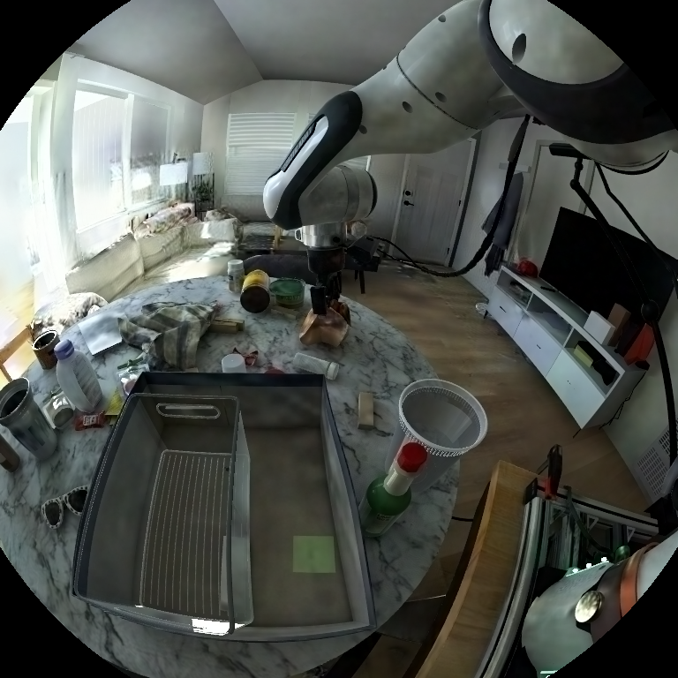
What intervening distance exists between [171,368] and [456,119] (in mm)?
597

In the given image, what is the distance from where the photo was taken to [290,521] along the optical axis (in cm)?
29.3

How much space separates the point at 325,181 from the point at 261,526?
1.547ft

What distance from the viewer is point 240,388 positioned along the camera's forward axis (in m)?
0.361

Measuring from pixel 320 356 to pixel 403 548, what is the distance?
0.411 m

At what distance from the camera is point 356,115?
19.0 cm

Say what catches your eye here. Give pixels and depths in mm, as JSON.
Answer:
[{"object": "clear plastic bin", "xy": [145, 486], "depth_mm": 260}, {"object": "green sauce bottle", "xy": [378, 513], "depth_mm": 239}, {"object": "snack bag", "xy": [338, 328], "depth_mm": 559}, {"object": "grey tapered container", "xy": [48, 440], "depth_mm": 251}, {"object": "sunglasses", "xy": [75, 500], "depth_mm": 208}]

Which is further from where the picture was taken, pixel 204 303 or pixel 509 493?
pixel 204 303

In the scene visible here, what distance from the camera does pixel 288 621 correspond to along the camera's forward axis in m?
0.182

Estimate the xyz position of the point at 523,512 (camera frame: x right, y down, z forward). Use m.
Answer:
(0.316, 0.298, 0.329)

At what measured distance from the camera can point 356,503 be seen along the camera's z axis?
0.221 metres

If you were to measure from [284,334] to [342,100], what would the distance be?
0.519 metres

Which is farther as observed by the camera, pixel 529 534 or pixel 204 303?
pixel 204 303

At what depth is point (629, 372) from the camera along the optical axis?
98.8 cm

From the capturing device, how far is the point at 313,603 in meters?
0.205

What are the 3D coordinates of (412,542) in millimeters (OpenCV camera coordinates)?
(97, 266, 281)

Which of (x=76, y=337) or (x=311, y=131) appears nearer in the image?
(x=311, y=131)

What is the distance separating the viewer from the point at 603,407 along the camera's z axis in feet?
3.765
